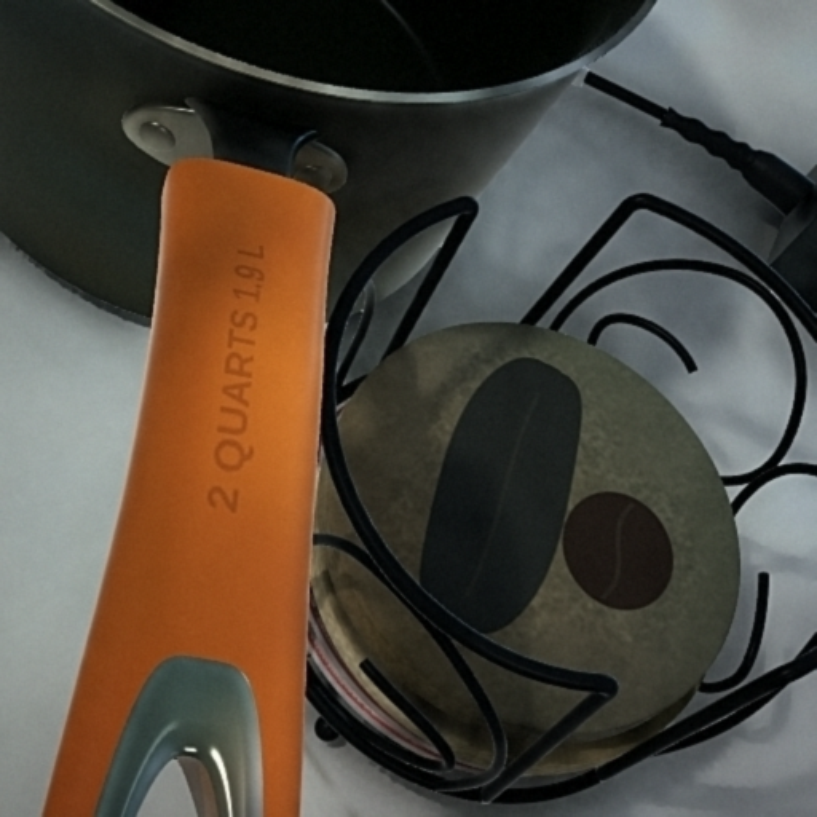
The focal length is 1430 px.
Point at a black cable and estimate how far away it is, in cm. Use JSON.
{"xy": [640, 102], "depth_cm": 42.9}
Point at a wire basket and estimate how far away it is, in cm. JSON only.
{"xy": [375, 562], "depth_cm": 24.9}
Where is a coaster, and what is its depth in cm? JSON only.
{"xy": [315, 623], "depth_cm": 30.8}
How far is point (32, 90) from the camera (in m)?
0.289
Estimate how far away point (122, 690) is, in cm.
15.7
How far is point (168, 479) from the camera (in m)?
0.173
